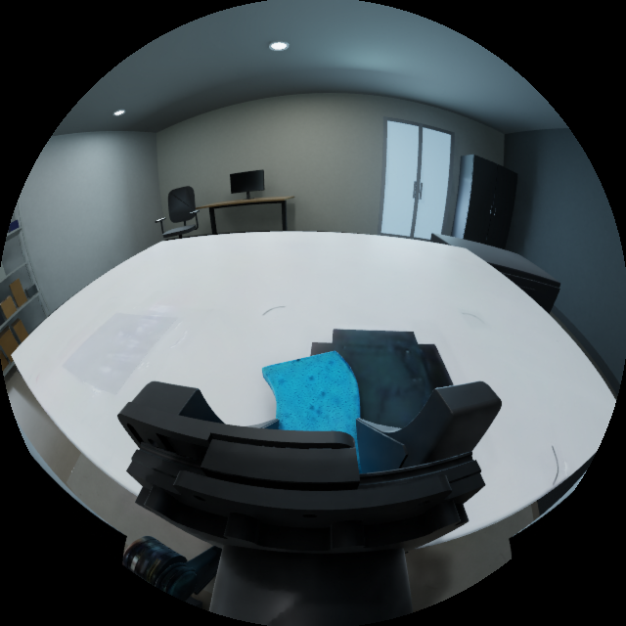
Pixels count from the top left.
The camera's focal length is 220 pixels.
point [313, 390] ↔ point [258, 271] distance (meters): 0.32
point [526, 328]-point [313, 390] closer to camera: point [313, 390]
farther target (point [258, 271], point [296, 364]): point [258, 271]
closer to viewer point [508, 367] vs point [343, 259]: point [508, 367]
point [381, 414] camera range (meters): 0.16
